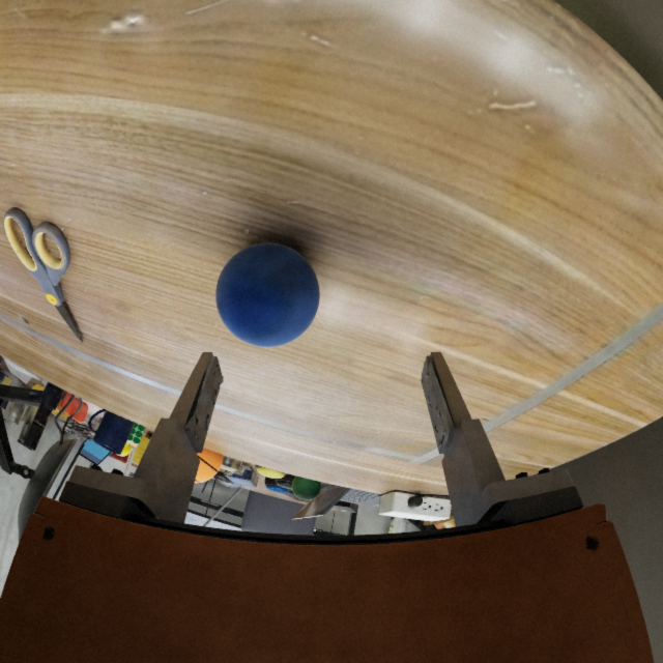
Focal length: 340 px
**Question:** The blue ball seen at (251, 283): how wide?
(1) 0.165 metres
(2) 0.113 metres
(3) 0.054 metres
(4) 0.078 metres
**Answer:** 3

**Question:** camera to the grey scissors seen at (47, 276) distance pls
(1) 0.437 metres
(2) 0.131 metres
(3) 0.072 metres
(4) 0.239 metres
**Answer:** 4

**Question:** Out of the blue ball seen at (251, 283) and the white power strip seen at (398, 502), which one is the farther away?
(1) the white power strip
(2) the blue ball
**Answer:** 1

